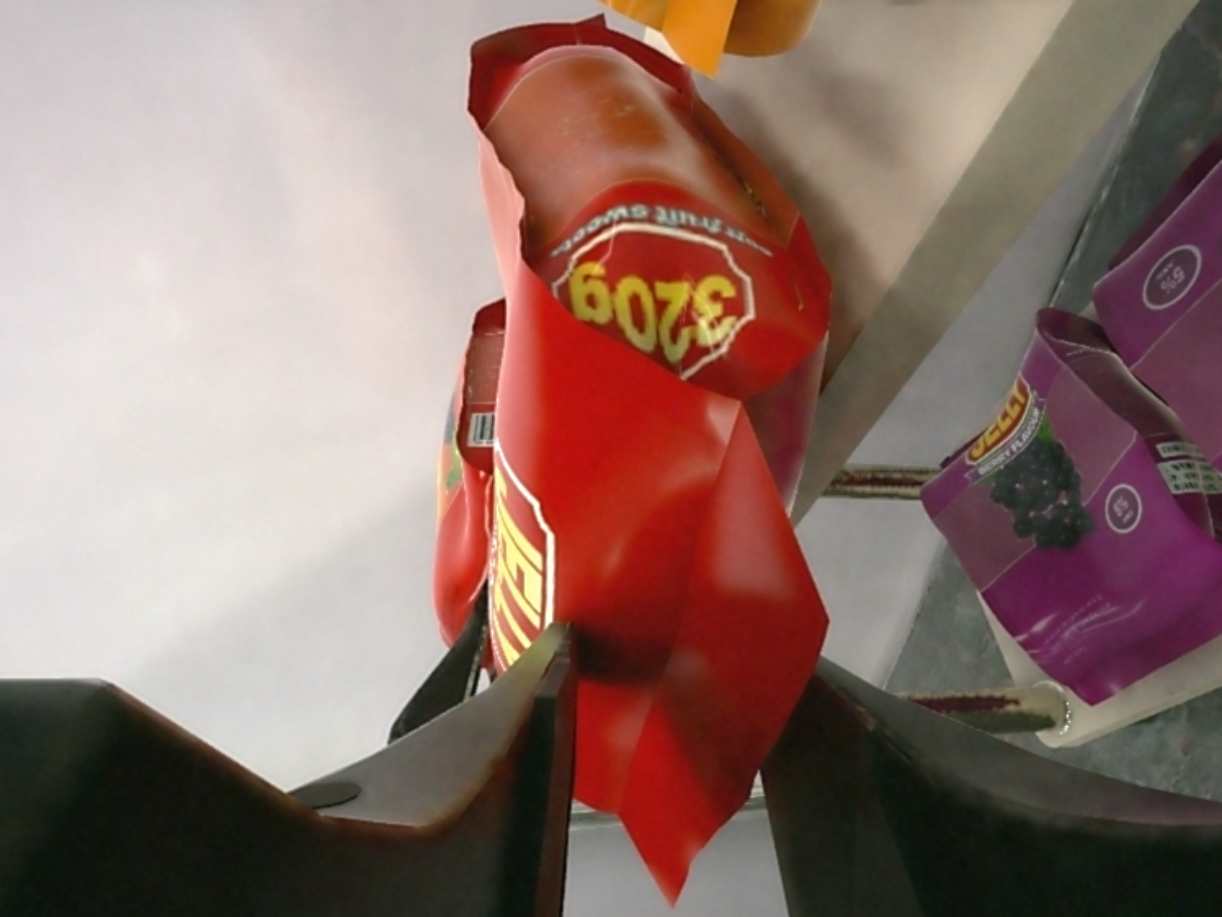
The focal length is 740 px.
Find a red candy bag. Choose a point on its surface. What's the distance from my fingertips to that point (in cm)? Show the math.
Where the fingertips would meet: pixel (665, 618), depth: about 12.3 cm
Red candy bag: pixel (626, 275), depth: about 10.2 cm
Ahead = object depth - fingertip depth = 10.2 - 12.3 = -2.1 cm
Right of the fingertips: about -0.7 cm
Down from the fingertips: about -5.2 cm
Straight-line distance = sqrt(ahead^2 + right^2 + down^2) = sqrt((-2.1)^2 + (-0.7)^2 + (-5.2)^2) = 5.7 cm
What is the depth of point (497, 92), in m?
0.159
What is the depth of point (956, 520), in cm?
44.2
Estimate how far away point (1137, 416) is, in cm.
33.8
